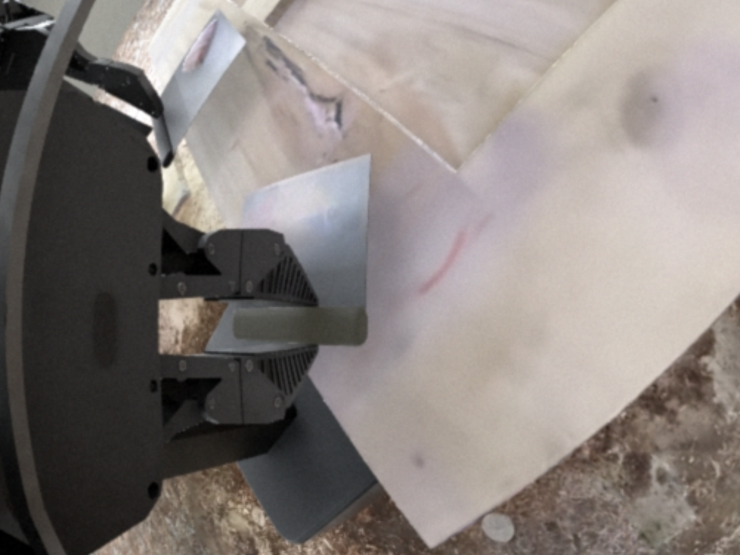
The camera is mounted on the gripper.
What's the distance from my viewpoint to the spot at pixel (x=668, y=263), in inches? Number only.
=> 5.0
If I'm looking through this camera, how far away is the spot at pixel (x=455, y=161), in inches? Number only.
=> 8.0
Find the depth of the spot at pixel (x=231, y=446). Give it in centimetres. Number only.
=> 73.6
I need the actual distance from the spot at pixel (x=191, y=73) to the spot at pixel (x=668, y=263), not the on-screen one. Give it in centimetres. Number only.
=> 41.1
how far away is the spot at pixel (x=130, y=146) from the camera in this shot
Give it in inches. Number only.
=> 2.8
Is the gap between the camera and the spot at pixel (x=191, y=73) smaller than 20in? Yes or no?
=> yes
